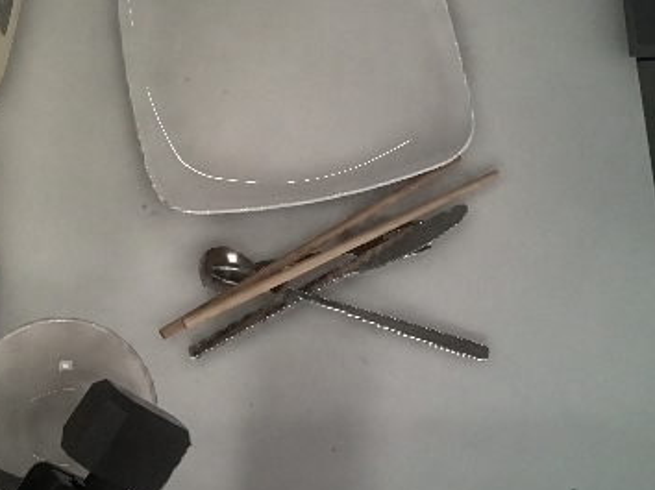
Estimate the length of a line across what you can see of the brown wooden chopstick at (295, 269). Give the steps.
Real size ≈ 24.1 cm
Edge pixels: (183, 324), (498, 171)
Size in the image = sqrt((498 - 183)^2 + (324 - 171)^2) = 350 px
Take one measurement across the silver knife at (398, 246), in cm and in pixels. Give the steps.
Real size ≈ 12.1 cm
Edge pixels: (309, 293), (468, 211)
Size in the image = sqrt((468 - 309)^2 + (293 - 211)^2) = 179 px
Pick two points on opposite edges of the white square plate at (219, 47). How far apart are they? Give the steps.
Real size ≈ 23.8 cm
Edge pixels: (127, 87), (451, 20)
Size in the image = sqrt((451 - 127)^2 + (87 - 20)^2) = 331 px
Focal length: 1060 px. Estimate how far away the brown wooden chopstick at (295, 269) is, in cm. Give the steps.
Depth = focal length * real size / size in the image = 1060 * 24.1 / 350 = 73.0 cm
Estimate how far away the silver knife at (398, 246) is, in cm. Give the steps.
Depth = focal length * real size / size in the image = 1060 * 12.1 / 179 = 71.7 cm
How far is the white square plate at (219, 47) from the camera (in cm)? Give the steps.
Depth = focal length * real size / size in the image = 1060 * 23.8 / 331 = 76.2 cm
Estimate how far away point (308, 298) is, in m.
0.706
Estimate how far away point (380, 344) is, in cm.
70.6
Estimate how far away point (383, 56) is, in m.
0.765
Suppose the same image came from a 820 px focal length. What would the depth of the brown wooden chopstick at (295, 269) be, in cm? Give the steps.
Depth = focal length * real size / size in the image = 820 * 24.1 / 350 = 56.5 cm
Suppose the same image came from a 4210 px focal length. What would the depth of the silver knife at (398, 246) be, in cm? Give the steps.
Depth = focal length * real size / size in the image = 4210 * 12.1 / 179 = 284.6 cm
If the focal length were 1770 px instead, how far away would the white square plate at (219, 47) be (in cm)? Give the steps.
Depth = focal length * real size / size in the image = 1770 * 23.8 / 331 = 127.3 cm
